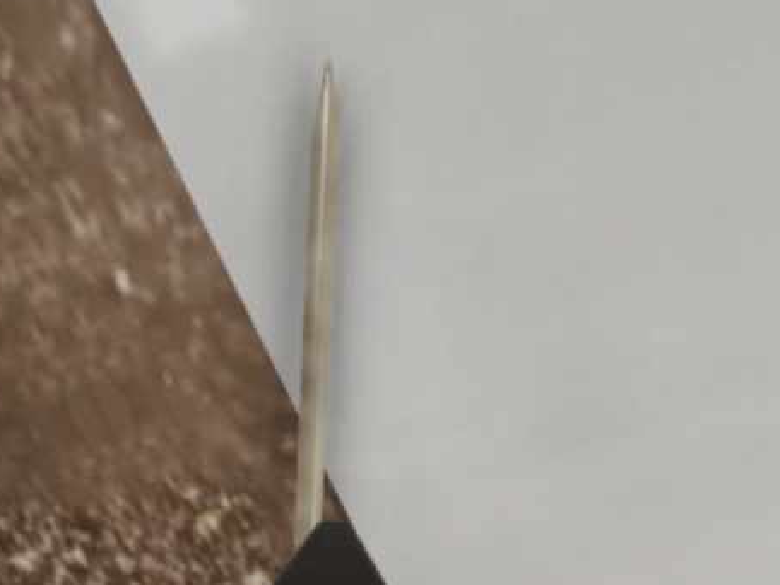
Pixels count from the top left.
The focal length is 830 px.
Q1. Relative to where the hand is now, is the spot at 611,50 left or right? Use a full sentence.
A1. To reach the spot at 611,50, the hand has to go right.

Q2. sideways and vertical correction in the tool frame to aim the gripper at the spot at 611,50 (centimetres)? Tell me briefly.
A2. Move 4.2 centimetres to the right and 6.1 centimetres up.

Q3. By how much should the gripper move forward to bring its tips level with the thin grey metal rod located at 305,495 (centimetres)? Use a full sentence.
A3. The along-axis distance from the fingertips to the thin grey metal rod located at 305,495 works out to 2.7 centimetres.

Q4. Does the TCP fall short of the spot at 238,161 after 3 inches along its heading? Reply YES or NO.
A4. NO

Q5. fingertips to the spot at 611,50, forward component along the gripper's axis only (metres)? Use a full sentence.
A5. The spot at 611,50 lies ahead of the gripper tips, along the gripper axis, by 0.046 metres.

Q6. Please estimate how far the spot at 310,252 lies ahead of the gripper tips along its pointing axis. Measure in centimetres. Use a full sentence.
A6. To be level with the spot at 310,252, the gripper must still advance 3.5 centimetres.

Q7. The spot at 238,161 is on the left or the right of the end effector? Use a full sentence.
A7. From the hand's current position, the spot at 238,161 is to the left.

